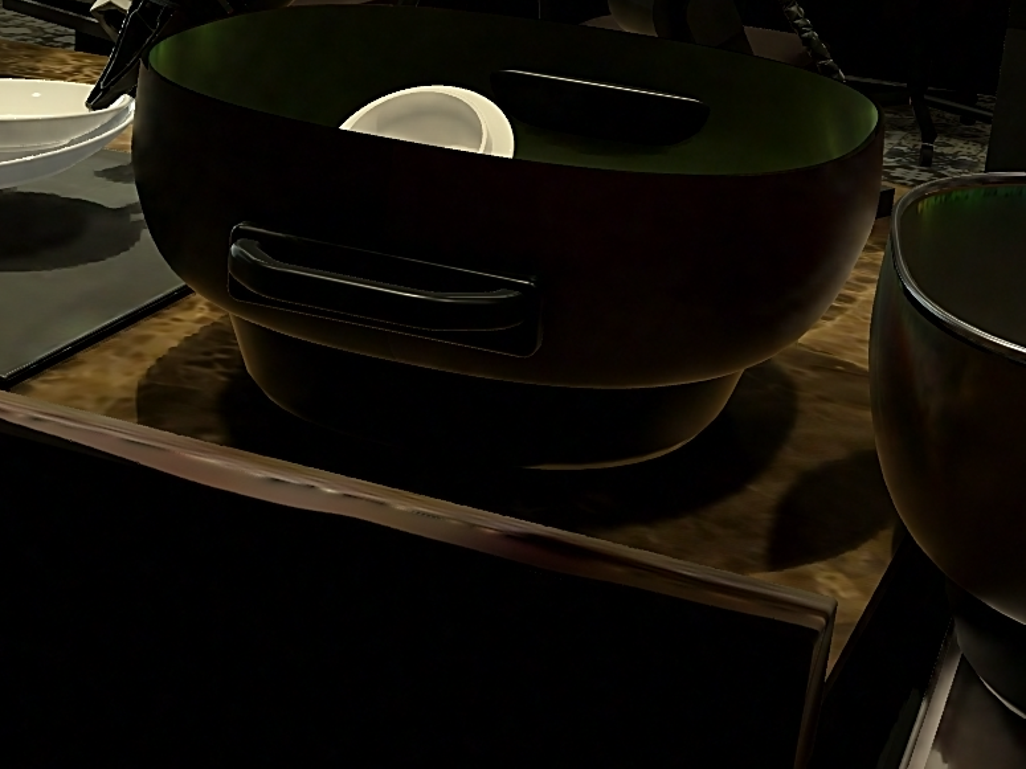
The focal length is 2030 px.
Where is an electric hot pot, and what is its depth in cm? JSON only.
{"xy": [313, 249], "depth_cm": 78.4}
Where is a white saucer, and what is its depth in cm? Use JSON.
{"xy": [39, 101], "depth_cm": 116.4}
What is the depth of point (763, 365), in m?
0.997
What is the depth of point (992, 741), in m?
0.693
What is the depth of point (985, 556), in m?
0.648
